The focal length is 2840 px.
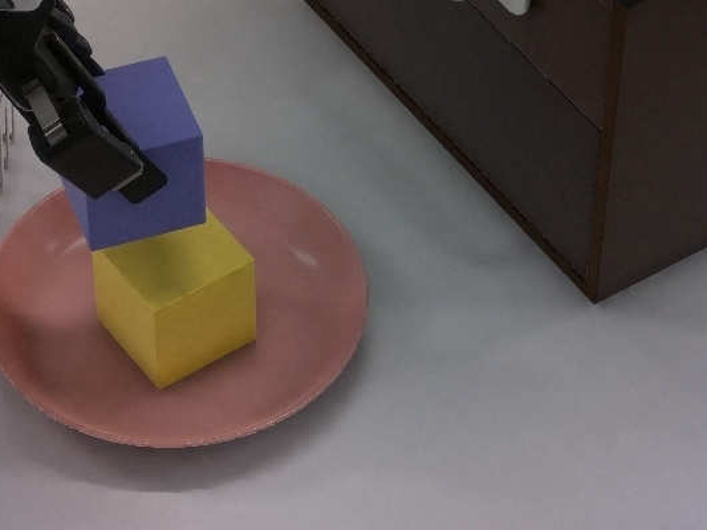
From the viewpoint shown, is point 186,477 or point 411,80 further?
point 411,80

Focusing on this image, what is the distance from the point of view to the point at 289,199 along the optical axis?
4.921 ft

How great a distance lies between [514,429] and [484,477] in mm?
34

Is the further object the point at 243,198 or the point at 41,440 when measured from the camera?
the point at 243,198

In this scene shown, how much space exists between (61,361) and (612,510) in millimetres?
290

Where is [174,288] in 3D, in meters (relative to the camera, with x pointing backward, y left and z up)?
(-1.397, 0.088, -0.011)

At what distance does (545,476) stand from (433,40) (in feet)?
0.84

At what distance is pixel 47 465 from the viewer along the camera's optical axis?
4.620 ft

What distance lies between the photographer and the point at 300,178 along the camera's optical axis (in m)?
1.54

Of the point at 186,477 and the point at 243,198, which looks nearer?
the point at 186,477

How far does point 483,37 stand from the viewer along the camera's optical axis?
1464mm

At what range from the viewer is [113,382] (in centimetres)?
143.7

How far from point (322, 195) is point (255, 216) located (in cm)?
4.5

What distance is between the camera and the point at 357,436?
1.42 m

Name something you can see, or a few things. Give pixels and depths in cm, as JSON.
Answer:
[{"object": "pink plate", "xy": [287, 240], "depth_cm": 149.9}, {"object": "purple cube", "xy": [161, 96], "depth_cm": 134.9}]

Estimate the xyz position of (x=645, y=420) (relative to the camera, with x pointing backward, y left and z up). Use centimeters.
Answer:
(-143.0, -14.7, -7.8)

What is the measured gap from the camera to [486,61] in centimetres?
147.3

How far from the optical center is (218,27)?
1621 millimetres
